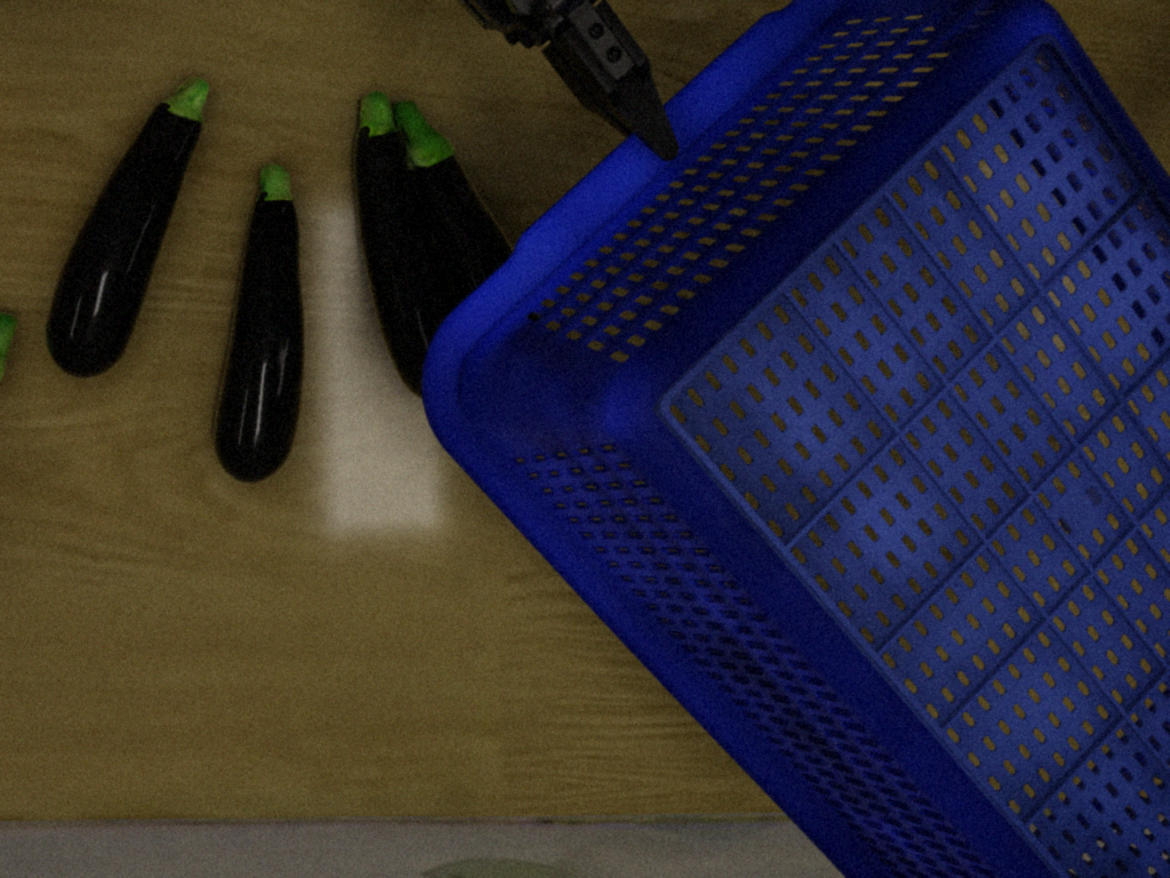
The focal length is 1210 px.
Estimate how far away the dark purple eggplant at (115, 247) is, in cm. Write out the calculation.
Real span ≈ 14.4 cm
Endpoints: (72, 377), (164, 100)
Span in the image = √((164 - 72)² + (377 - 100)²) = 292 px
Depth = focal length · real span / span in the image = 1210 · 14.4 / 292 = 59.7 cm
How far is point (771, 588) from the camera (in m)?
0.373
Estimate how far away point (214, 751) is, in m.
0.674
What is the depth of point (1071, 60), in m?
0.378
